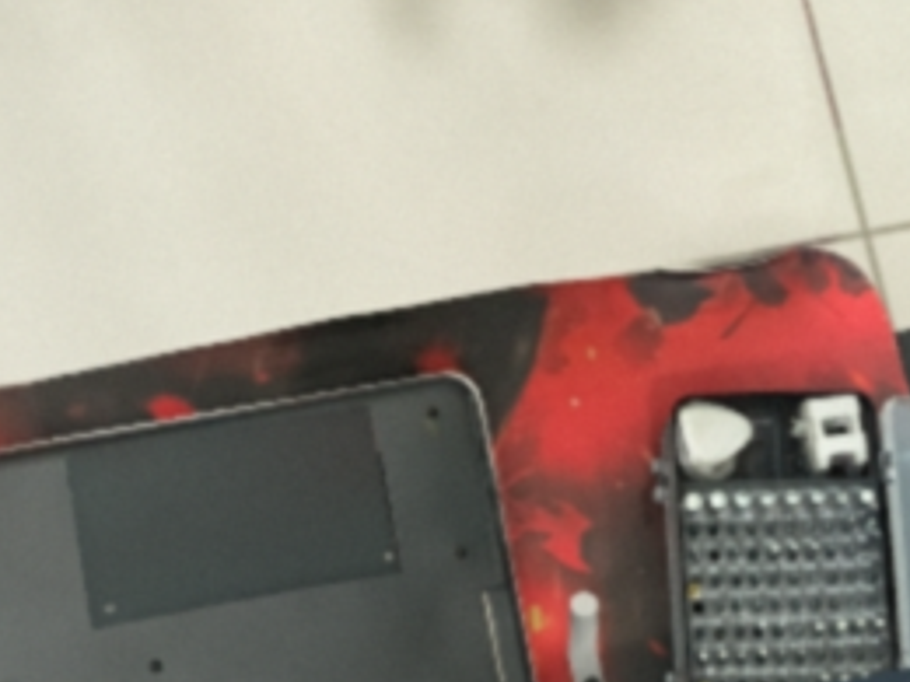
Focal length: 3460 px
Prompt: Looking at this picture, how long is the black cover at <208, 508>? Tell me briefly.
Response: Best guess, 0.13 m.

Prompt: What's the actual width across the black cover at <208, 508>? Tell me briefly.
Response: That'd be about 0.08 m.

